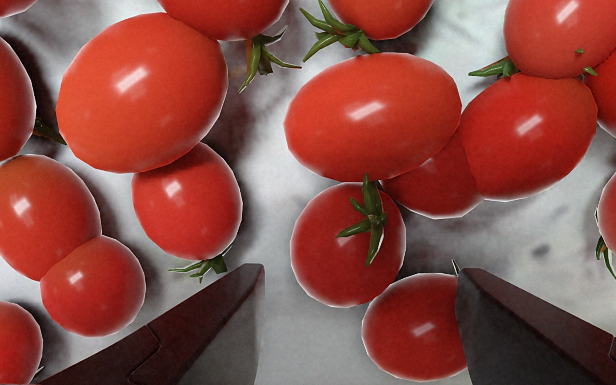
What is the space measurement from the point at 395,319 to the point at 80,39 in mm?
99

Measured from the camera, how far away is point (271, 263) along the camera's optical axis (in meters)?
0.141

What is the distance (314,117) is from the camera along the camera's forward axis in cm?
10.4

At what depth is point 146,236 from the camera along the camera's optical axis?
14.0 cm

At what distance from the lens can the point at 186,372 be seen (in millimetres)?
62

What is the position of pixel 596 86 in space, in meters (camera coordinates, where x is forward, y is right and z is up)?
(0.106, 0.058, 0.021)

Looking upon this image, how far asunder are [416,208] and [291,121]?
3.3cm

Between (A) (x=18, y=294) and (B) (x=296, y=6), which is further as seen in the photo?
(A) (x=18, y=294)

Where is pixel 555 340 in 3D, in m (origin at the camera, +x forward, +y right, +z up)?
(0.071, 0.033, -0.020)

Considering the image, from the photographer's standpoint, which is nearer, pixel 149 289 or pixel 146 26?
pixel 146 26

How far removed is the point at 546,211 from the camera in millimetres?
134

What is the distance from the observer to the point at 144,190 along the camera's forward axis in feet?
0.372

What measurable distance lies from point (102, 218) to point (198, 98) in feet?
0.196

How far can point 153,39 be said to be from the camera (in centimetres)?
9.2

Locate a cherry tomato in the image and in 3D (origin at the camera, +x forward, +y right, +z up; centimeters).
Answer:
[356,235], at (11.1, 1.0, -0.9)

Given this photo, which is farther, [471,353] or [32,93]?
[32,93]

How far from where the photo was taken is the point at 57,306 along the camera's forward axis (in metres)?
0.120

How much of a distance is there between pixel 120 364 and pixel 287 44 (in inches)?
3.29
